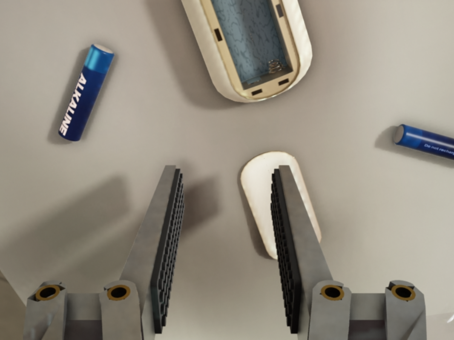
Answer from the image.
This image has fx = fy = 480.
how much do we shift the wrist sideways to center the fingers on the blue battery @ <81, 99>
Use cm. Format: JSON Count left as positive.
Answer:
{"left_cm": 6.2}
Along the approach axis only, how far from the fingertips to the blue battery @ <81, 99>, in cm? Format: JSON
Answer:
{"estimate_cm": 1.8}
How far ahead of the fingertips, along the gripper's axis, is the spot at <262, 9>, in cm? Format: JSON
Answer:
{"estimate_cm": 2.9}
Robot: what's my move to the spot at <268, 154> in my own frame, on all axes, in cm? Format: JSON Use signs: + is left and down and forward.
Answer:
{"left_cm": -1.9, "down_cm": -0.3, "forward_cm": 3.0}
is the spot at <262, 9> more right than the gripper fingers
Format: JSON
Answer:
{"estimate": true}
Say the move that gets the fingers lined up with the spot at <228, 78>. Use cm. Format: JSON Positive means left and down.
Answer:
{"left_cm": 0.0, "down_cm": -4.4}
